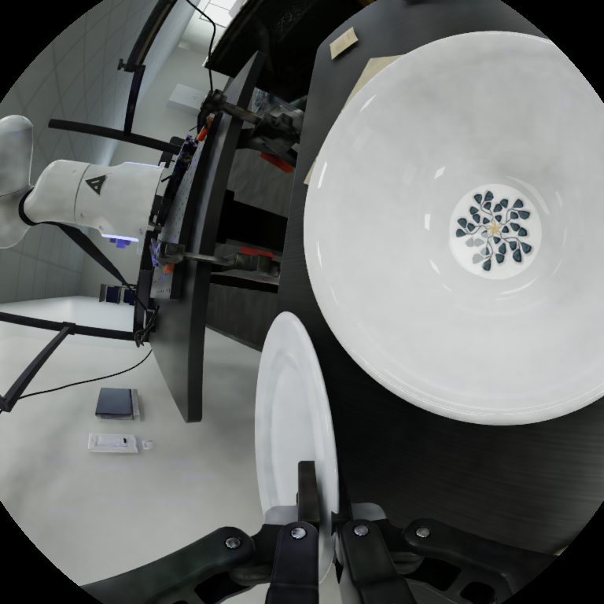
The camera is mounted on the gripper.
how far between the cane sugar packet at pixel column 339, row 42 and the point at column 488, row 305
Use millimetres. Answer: 363
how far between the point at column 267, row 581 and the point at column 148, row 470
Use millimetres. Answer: 456
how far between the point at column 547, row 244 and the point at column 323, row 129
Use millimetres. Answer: 231
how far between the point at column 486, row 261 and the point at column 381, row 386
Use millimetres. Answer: 93
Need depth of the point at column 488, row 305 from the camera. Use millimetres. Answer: 90
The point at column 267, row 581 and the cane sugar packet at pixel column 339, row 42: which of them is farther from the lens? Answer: cane sugar packet at pixel column 339, row 42
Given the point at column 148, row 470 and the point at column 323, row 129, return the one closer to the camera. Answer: point at column 323, row 129
